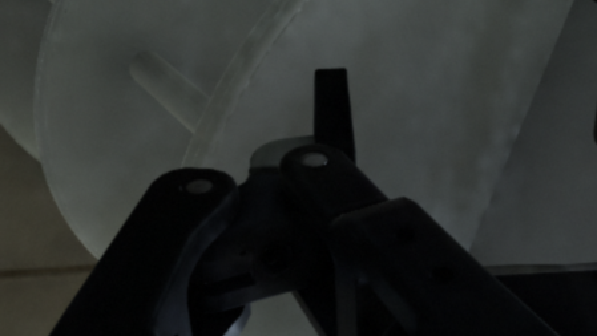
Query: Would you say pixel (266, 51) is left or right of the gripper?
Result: left
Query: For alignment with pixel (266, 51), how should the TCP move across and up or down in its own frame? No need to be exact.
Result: left by 3 in / down by 4 in
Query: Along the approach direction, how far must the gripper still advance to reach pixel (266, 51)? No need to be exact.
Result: 10 in
